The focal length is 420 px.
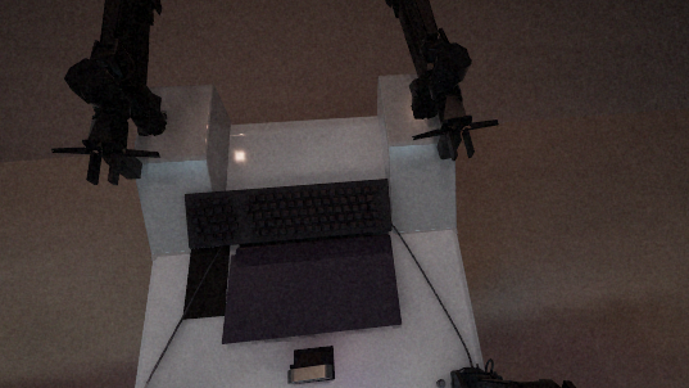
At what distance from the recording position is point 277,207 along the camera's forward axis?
95.0cm

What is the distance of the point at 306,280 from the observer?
3.008ft

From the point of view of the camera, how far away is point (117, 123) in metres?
0.808

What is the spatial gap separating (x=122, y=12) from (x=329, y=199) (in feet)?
1.749

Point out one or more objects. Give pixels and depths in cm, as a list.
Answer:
- keyboard (244, 226): 94.9 cm
- dark rectangular slab (272, 292): 90.5 cm

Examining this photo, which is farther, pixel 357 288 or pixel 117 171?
pixel 357 288

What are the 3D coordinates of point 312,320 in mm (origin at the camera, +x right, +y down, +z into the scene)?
(-63, 257, 859)

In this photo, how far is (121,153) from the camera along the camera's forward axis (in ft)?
2.736

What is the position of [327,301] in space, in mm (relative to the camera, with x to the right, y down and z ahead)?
(-33, 224, 883)

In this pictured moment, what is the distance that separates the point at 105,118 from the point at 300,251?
1.433ft

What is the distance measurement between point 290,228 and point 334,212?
10.0 centimetres

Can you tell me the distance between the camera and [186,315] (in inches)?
36.27

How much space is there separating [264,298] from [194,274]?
0.595ft

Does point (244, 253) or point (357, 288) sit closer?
point (357, 288)

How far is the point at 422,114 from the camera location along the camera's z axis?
3.191 feet

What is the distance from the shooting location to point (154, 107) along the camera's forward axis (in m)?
0.918

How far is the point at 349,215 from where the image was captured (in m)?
0.940

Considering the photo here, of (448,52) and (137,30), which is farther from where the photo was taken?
(137,30)
